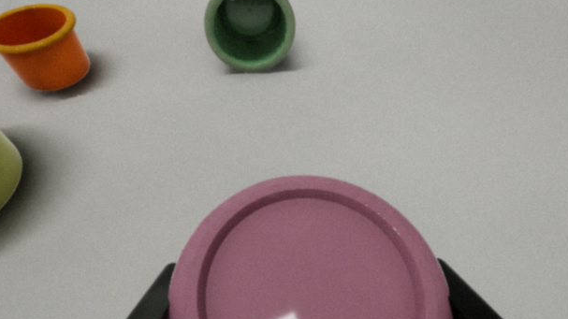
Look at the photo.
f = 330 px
How far away from the viewer does the green stacking cup at pixel x=252, y=41 sit in centimeters?
=> 24.1 cm
Which is more close to camera, the pink stacking cup at pixel x=249, y=309 or the spot at x=150, y=163?
=> The pink stacking cup at pixel x=249, y=309
Tell me if the spot at x=428, y=14 is beyond 70 cm from the camera.
=> Nope
From where this photo was taken, how far away is the orange cup at pixel x=46, y=64 in centimeters?
=> 19.1 cm
The spot at x=219, y=130 and the spot at x=313, y=228: which of them is farther from the lens?
=> The spot at x=219, y=130
Tell me which of the spot at x=19, y=125 and the spot at x=54, y=253 is more distant from the lens.
=> The spot at x=19, y=125
What depth does the camera see the spot at x=2, y=197 at in centimeters?
=> 15.0 cm
